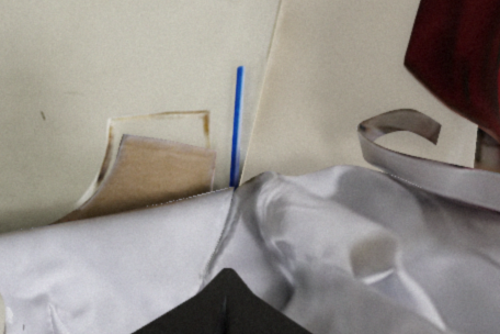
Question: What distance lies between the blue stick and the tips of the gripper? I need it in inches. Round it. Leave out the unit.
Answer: 5

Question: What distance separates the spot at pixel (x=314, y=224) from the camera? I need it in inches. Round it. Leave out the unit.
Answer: 6

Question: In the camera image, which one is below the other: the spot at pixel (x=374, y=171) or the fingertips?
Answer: The fingertips

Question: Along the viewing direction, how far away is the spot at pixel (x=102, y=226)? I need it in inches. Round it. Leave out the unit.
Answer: 8

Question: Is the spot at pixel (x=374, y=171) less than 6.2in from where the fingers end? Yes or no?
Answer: Yes

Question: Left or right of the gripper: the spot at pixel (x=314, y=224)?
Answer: right

